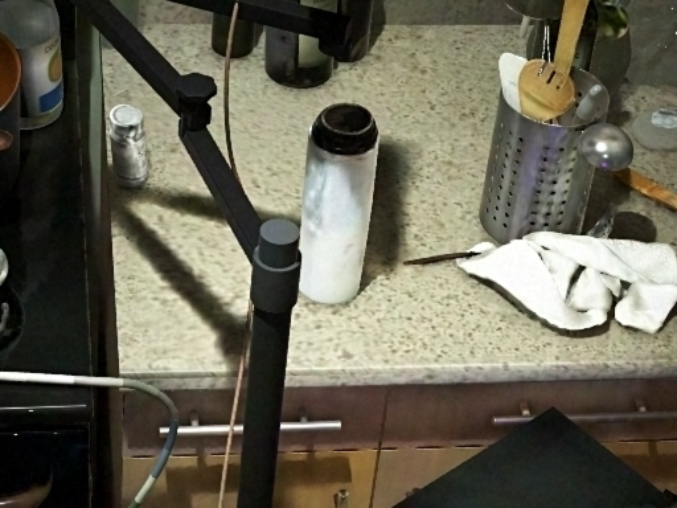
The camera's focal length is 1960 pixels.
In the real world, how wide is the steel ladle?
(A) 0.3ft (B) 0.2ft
B
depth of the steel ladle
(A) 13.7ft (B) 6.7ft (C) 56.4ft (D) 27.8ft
B
